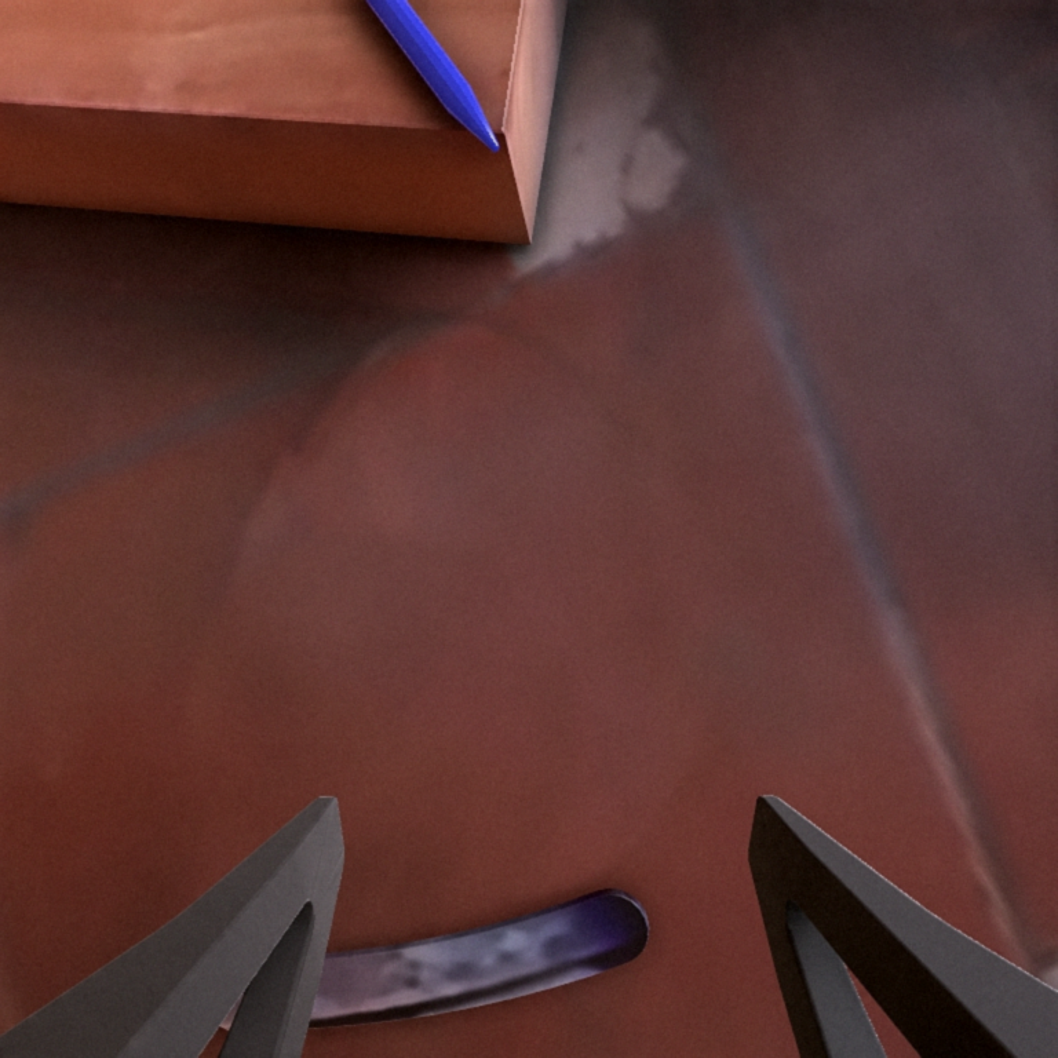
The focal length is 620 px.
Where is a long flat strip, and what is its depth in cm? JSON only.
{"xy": [522, 945], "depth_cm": 18.1}
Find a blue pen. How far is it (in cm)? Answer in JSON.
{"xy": [412, 30], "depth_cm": 12.7}
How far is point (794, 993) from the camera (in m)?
0.09
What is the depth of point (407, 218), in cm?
17.7
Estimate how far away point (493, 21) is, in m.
0.13
